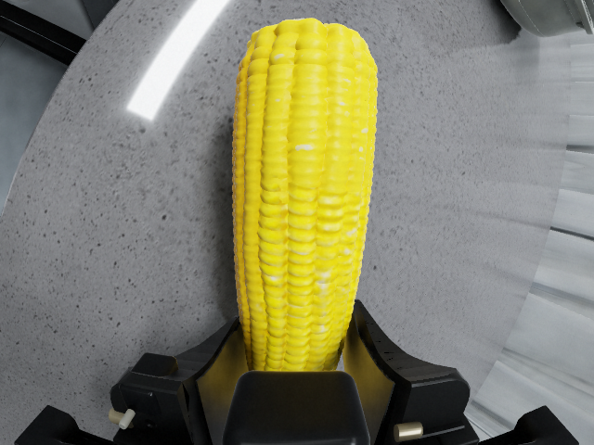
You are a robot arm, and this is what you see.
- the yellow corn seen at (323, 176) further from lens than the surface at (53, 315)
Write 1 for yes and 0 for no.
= 0
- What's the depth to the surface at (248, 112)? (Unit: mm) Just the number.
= 82
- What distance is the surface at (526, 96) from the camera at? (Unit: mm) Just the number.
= 289
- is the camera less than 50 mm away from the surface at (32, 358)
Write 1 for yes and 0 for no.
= 0
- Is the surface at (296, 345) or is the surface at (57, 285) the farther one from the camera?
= surface at (57, 285)
